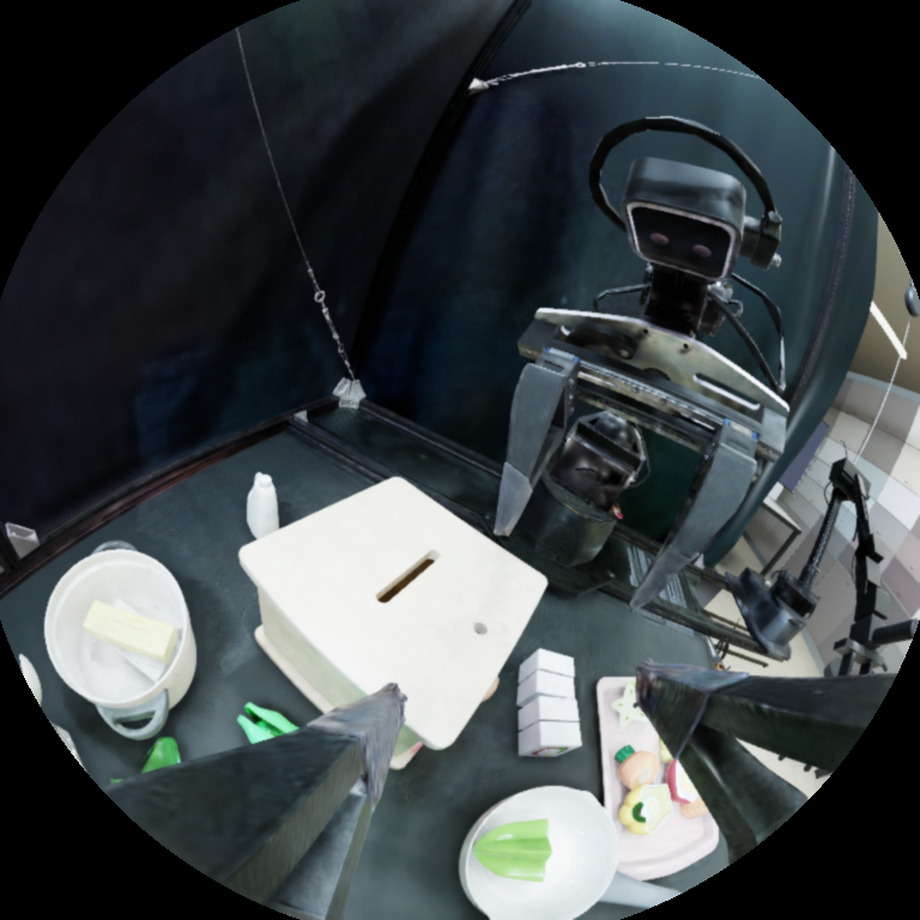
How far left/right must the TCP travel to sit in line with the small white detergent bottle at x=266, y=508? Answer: Left by 19.5 cm
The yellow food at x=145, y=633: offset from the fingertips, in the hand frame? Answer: Left by 22.4 cm; down by 5.7 cm; forward by 5.2 cm
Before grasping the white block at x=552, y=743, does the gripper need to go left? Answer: No
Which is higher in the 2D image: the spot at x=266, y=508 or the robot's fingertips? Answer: The spot at x=266, y=508
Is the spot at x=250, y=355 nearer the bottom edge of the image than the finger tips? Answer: No
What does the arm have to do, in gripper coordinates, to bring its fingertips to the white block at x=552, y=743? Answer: Right by 5.0 cm; down by 15.3 cm; forward by 9.3 cm
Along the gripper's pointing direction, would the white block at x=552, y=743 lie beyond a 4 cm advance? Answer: Yes
